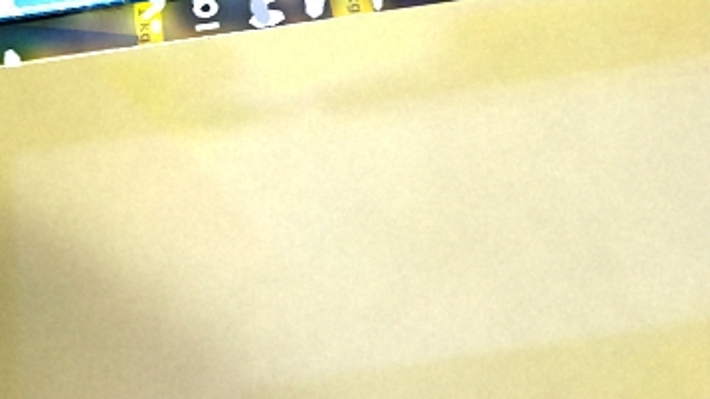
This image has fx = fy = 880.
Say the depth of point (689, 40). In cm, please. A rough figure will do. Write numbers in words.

Thirty-nine centimetres

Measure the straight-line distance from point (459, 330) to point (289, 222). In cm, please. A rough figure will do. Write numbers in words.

Eight centimetres

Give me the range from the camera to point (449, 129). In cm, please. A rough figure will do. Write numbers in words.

Thirty-six centimetres

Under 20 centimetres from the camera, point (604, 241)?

No

